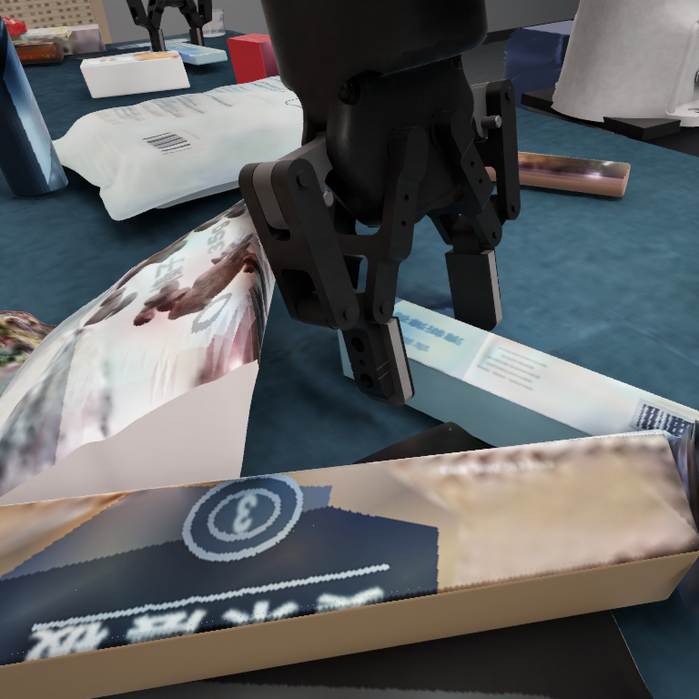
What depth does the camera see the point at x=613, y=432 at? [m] 0.212
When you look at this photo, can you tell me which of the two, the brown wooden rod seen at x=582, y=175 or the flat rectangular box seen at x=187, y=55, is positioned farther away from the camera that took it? flat rectangular box
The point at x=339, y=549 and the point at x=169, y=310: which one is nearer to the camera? point at x=339, y=549
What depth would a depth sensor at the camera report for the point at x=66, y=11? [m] 1.694
